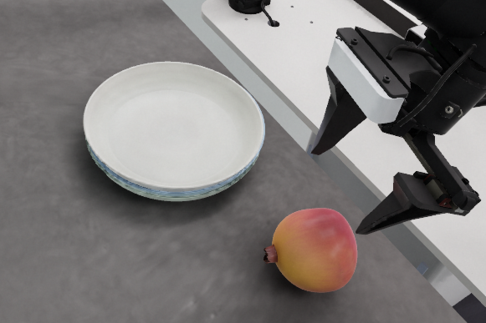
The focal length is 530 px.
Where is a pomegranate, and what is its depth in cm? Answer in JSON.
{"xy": [324, 238], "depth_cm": 46.3}
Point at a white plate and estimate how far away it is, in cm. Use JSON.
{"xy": [138, 128], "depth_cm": 60.3}
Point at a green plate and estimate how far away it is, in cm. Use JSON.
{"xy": [190, 197], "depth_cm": 53.5}
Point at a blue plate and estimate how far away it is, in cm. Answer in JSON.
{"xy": [198, 192], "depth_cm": 53.4}
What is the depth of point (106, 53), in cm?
72.6
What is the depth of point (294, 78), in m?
0.736
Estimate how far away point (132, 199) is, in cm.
56.0
